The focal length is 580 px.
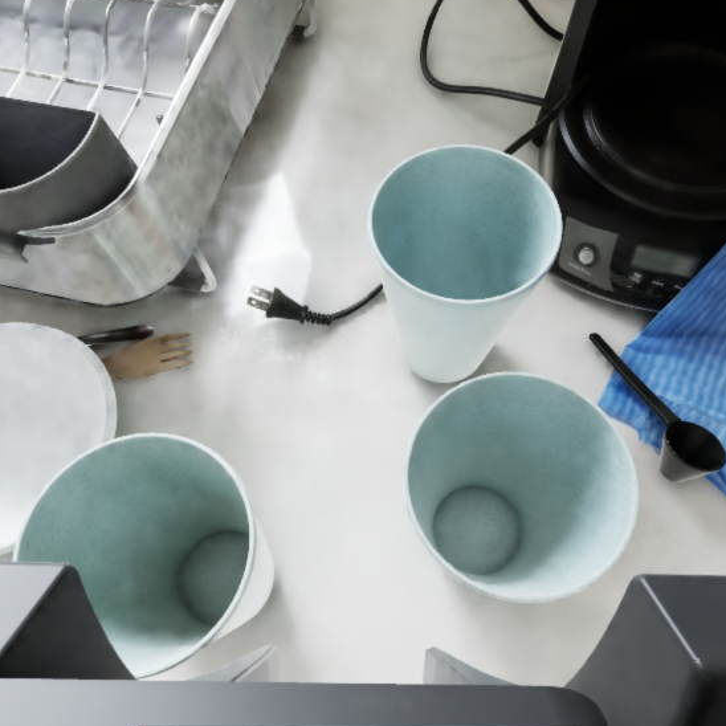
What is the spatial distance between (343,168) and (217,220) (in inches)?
4.07

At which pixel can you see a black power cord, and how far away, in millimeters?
(290, 309), 379 millimeters

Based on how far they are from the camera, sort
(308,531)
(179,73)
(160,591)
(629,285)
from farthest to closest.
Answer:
1. (179,73)
2. (629,285)
3. (308,531)
4. (160,591)

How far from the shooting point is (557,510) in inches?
11.15

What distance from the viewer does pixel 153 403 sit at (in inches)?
14.97

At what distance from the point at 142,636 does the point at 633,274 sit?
0.343 meters

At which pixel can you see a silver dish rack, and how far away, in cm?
(172, 29), 50.5 cm

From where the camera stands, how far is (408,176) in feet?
0.963

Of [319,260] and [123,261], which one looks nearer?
[123,261]

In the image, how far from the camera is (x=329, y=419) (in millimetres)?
370

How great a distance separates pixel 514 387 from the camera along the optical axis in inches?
9.62

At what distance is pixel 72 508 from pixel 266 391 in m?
0.157

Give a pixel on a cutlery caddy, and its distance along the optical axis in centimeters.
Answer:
[21,150], 31.2 centimeters

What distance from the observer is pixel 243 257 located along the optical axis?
1.395 ft

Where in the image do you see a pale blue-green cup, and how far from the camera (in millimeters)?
(530, 478), 303 millimeters

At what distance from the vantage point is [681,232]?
35.7cm

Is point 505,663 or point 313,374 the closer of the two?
point 505,663

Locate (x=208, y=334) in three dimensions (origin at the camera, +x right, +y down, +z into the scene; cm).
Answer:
(-10.5, -1.9, 40.0)

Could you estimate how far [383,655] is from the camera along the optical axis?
310mm

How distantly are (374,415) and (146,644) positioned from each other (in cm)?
18.1

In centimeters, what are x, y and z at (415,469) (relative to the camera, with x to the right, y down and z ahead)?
(2.2, 4.5, 24.2)
